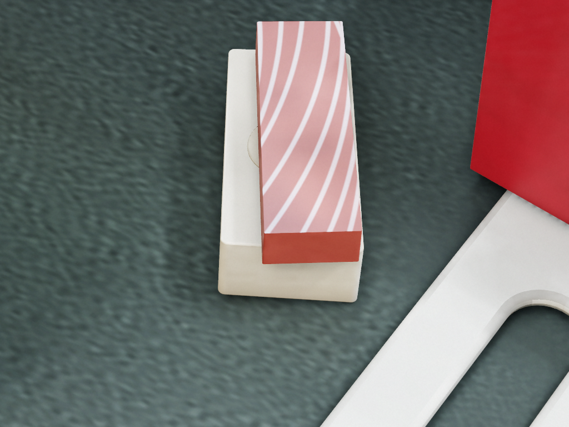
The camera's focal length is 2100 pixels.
Prompt: Is the separation between the toy salmon slice near (325, 216) and the camera under 400mm?
Response: no

Prompt: Give an estimate of the distance between the toy salmon slice near (325, 216) and point (531, 381). In mm, please.
Response: 70mm

Prompt: Work out how far point (546, 163) is from point (225, 212). In mm, please.
Response: 87mm

Prompt: What is the depth value of point (546, 163) in mm?
Response: 561mm

Prompt: From this vantage point, how far off is point (388, 410) in mm?
Response: 533mm

Prompt: distance camera point (531, 381)
In mm, please.
Response: 548mm

